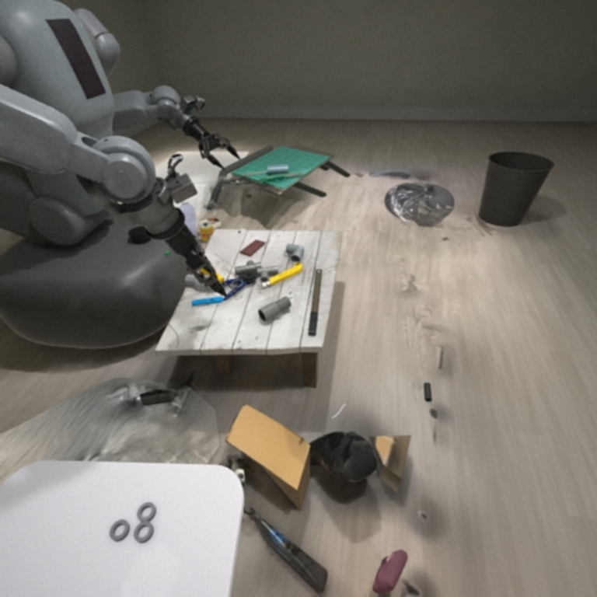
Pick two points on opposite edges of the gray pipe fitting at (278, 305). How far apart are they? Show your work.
True size ≈ 8.2 cm
Edges: (259, 316), (289, 300)
Size in pixels = sqrt((289 - 259)^2 + (316 - 300)^2) = 34 px
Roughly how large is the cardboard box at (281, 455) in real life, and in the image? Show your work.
True size ≈ 20.3 cm
Edges: (237, 414), (309, 481)
Size in pixels = sqrt((309 - 237)^2 + (481 - 414)^2) = 98 px
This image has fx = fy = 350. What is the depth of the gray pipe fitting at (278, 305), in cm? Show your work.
Distance = focal length * true size / size in pixels = 350 * 8.2 / 34 = 84.4 cm
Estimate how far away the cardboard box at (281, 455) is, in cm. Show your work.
Distance = focal length * true size / size in pixels = 350 * 20.3 / 98 = 72.5 cm
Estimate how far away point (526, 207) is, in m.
1.538
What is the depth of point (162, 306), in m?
1.041
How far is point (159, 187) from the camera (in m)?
0.576
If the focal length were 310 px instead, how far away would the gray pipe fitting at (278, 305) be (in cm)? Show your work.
Distance = focal length * true size / size in pixels = 310 * 8.2 / 34 = 74.8 cm
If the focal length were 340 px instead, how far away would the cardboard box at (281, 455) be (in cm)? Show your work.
Distance = focal length * true size / size in pixels = 340 * 20.3 / 98 = 70.4 cm
